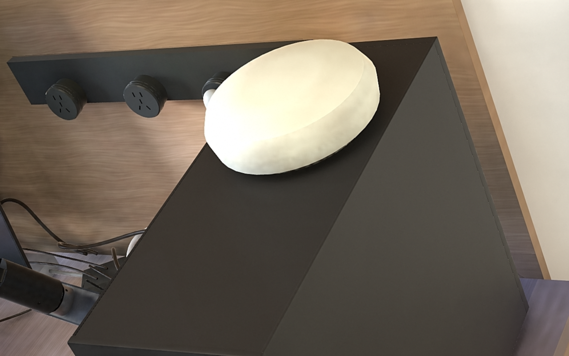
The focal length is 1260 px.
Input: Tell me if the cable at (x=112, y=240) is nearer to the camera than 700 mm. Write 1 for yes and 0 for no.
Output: 0
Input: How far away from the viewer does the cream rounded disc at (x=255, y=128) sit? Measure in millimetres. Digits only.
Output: 1198
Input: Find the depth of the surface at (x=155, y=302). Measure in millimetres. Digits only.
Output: 1135
